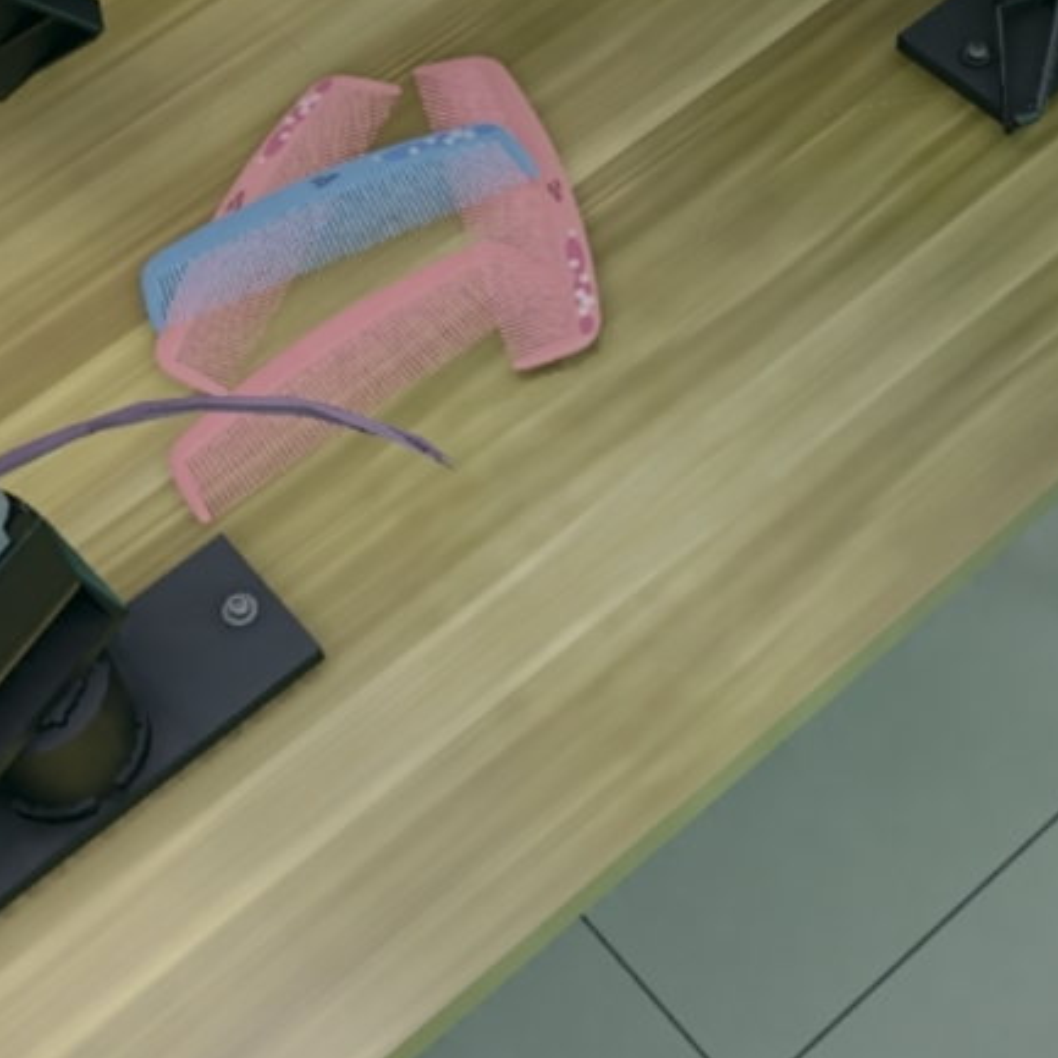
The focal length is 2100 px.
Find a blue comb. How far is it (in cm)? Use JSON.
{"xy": [345, 174], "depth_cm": 102.8}
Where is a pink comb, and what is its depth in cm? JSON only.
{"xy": [548, 226], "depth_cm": 100.0}
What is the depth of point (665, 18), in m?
1.080
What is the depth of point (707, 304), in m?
0.969
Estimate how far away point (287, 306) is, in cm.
99.7
